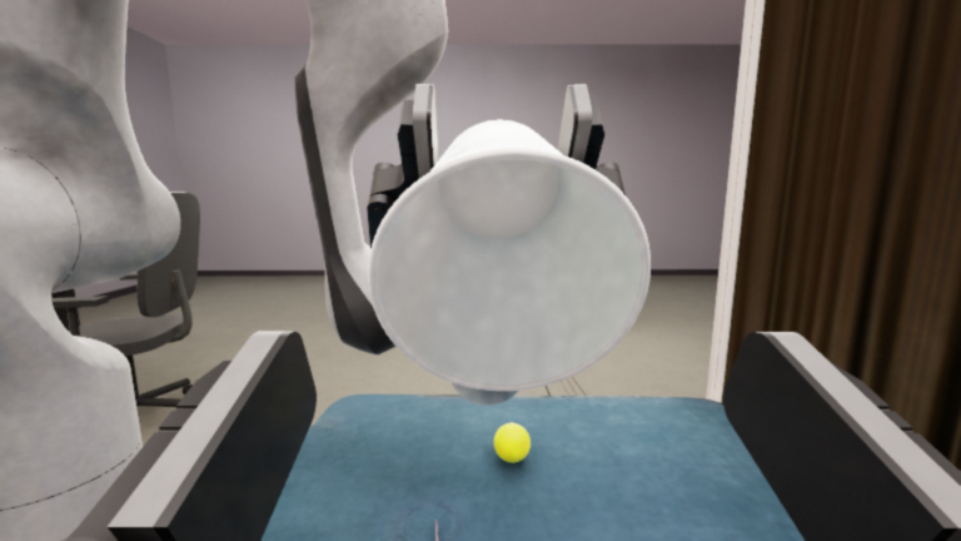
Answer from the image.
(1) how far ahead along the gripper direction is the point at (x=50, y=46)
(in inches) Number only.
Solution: 8.9
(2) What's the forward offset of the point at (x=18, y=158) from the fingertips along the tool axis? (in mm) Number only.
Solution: 217
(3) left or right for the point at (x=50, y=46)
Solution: left
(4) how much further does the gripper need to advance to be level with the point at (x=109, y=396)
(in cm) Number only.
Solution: 16.5
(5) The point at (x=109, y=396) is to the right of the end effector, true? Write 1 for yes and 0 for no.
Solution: 0
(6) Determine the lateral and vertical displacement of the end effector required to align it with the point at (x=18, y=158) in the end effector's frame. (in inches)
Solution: left: 12.8, down: 0.7
